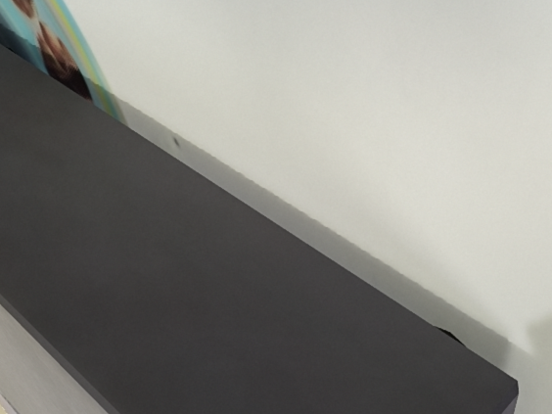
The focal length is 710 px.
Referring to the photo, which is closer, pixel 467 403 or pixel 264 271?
pixel 467 403

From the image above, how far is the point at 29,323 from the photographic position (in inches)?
9.32

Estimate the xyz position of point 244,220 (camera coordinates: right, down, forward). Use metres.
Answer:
(-0.011, 0.005, 0.262)

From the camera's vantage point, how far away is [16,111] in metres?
0.328

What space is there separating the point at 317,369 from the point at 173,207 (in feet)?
0.301

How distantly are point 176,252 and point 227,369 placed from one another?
0.179 feet

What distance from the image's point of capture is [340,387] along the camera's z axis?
0.678 feet

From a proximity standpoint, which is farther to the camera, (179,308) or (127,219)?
(127,219)

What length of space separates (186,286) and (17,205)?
0.273 feet

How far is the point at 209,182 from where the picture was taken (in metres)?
0.280

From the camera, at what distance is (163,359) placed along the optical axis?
0.221 metres

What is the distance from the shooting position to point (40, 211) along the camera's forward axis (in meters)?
0.276

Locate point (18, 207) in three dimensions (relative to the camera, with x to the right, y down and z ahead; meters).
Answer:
(-0.097, 0.001, 0.279)

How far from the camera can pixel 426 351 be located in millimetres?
212

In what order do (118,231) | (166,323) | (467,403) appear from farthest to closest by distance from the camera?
1. (118,231)
2. (166,323)
3. (467,403)

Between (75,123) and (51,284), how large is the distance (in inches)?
3.63

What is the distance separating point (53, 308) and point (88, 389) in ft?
0.117

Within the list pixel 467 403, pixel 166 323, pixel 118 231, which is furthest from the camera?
pixel 118 231

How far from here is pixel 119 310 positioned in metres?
0.237

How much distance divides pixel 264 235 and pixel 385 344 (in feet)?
0.207

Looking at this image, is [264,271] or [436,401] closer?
[436,401]

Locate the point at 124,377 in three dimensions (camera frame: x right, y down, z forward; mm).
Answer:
(-45, 51, 217)

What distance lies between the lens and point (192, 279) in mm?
244
